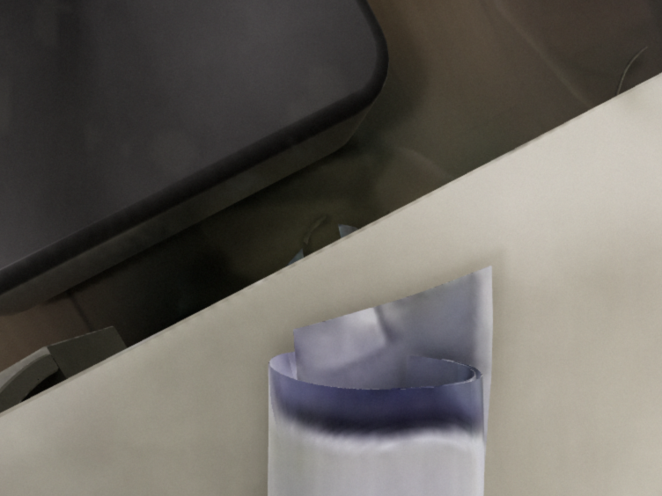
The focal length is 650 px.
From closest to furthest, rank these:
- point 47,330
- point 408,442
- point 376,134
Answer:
point 408,442, point 47,330, point 376,134

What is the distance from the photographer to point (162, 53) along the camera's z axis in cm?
69.1

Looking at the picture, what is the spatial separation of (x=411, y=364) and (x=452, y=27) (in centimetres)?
98.4

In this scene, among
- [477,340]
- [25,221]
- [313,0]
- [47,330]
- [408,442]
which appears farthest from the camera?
[47,330]

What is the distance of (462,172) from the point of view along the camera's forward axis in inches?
41.24

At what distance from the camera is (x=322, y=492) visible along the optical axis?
4.90 inches

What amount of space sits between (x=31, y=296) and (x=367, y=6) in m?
0.491

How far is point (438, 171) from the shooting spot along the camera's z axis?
3.422ft

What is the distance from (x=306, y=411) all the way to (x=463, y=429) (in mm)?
32

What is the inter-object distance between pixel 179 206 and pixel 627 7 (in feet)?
2.796

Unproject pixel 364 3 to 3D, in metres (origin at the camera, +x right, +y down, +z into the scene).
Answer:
(0.039, -0.259, 0.721)

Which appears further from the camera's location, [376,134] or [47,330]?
[376,134]

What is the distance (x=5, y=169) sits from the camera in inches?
26.31

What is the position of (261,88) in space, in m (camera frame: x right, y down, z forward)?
(-0.067, -0.161, 0.700)

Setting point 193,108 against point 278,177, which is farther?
point 278,177

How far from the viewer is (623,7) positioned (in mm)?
1097

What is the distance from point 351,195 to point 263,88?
1.144 feet

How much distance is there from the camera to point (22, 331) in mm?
960

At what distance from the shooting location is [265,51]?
703 mm

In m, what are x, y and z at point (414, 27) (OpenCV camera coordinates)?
(0.134, -0.344, 1.051)

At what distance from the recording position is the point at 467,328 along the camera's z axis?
17.0 cm

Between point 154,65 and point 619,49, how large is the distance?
0.792 metres

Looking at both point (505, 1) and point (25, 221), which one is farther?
point (505, 1)
